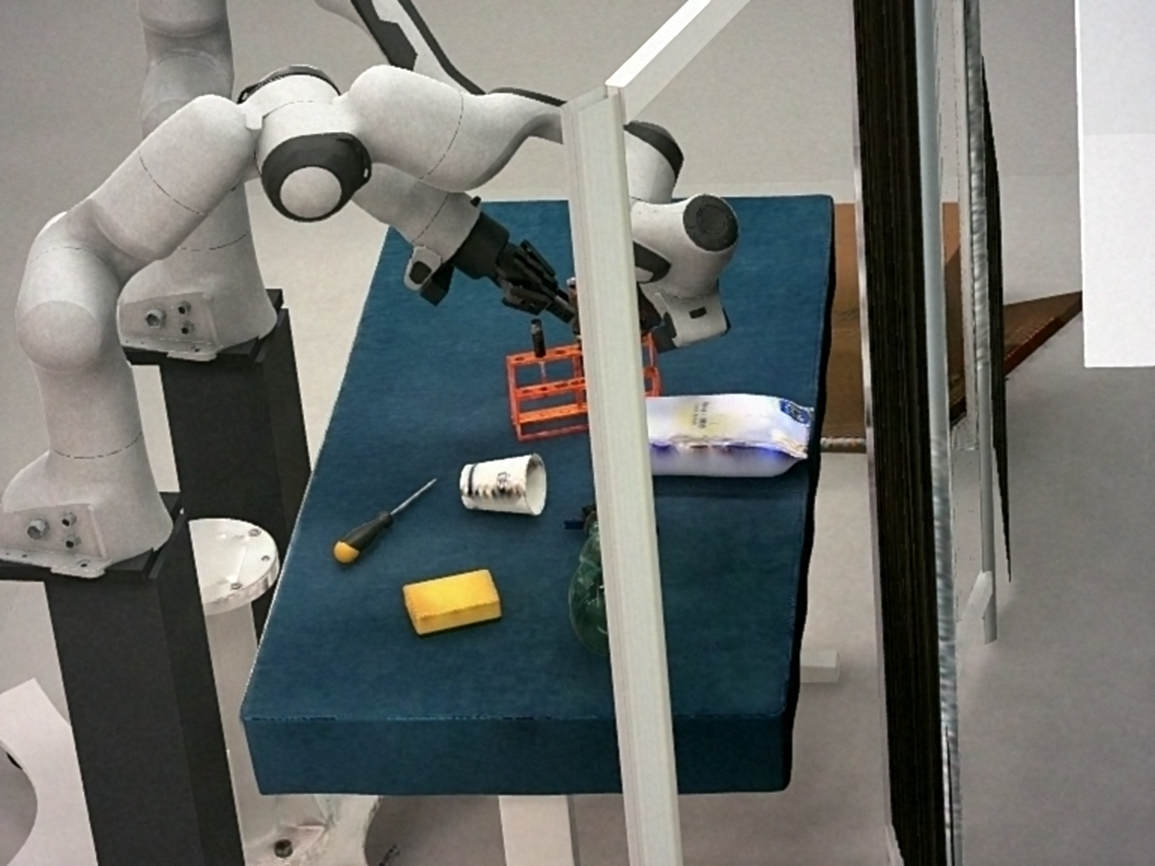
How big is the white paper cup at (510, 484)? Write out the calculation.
True span ≈ 10.6 cm
Endpoints: (460, 484), (545, 484)
Apparent span = 545 - 460 = 85 px
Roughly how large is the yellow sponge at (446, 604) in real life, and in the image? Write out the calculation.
True span ≈ 10.3 cm
Endpoints: (409, 613), (497, 594)
Apparent span = √((497 - 409)² + (613 - 594)²) = 90 px
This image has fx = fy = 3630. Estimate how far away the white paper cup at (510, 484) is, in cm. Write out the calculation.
Depth = focal length × true span / apparent span = 3630 × 10.6 / 85 = 452.7 cm
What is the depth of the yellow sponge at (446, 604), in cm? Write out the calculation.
Depth = focal length × true span / apparent span = 3630 × 10.3 / 90 = 415.4 cm
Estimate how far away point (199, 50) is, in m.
4.55
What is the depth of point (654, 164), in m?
4.19
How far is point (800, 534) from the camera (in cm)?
422.3
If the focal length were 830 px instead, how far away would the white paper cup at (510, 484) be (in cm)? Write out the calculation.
Depth = focal length × true span / apparent span = 830 × 10.6 / 85 = 103.5 cm
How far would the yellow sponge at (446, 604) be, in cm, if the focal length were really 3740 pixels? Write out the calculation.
Depth = focal length × true span / apparent span = 3740 × 10.3 / 90 = 428.0 cm
